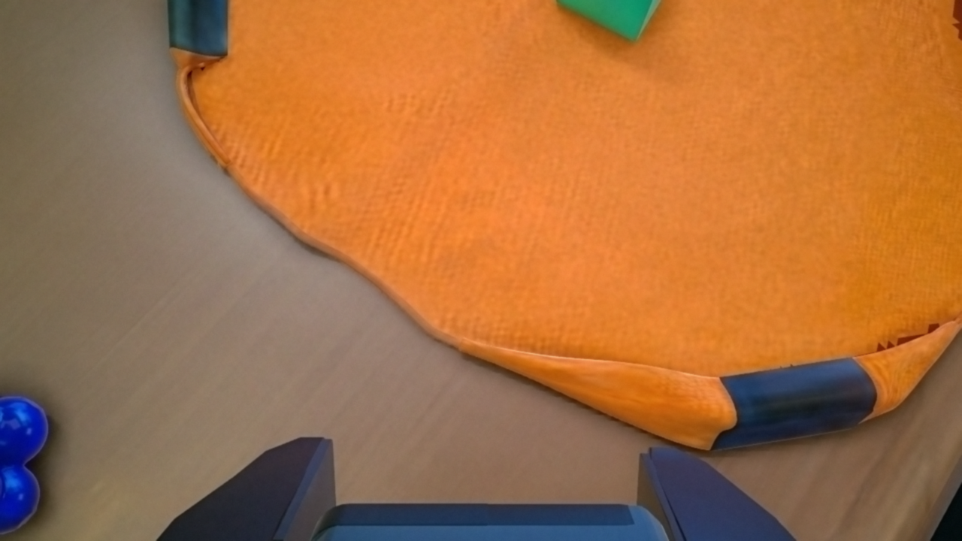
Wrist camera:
* **sideways and up-down end effector shift to the point at (255, 207):** 2.7 in left, then 1.6 in up
* **nearest fingertip candidate the point at (485, 394) vs the point at (386, 54):** the point at (485, 394)
* **fingertip plane to the point at (255, 207):** 3.8 in
